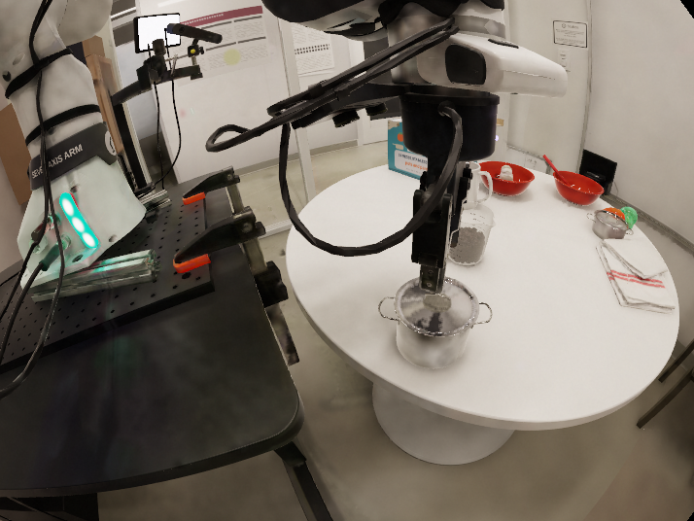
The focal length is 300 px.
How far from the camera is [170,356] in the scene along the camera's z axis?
201 millimetres

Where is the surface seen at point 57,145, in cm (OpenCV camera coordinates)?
(-31.0, -12.7, 19.6)

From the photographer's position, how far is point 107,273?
0.249 meters

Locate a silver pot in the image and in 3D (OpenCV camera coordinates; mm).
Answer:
(426, 355), at (89, 106, 315)

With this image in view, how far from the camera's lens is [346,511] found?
70.0cm

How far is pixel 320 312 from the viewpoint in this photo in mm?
428

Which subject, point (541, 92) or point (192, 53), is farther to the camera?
point (192, 53)

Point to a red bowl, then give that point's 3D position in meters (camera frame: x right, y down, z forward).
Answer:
(575, 193), at (0.591, -0.173, 0.601)

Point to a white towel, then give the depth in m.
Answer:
(634, 284), 0.364 m

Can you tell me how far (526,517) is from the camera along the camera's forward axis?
1.879 feet

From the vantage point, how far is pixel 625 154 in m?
0.909

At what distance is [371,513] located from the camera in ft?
2.258

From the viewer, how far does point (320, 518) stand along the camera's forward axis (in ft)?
2.103

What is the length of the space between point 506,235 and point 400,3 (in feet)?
1.688

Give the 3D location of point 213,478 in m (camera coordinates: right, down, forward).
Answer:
(-0.468, 0.774, 0.784)

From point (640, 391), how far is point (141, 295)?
60.9 cm

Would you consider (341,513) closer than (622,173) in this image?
Yes

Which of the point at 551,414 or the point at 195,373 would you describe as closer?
the point at 195,373

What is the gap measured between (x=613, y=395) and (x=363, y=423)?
2.882 ft

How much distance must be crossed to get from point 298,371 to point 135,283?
1.009 meters
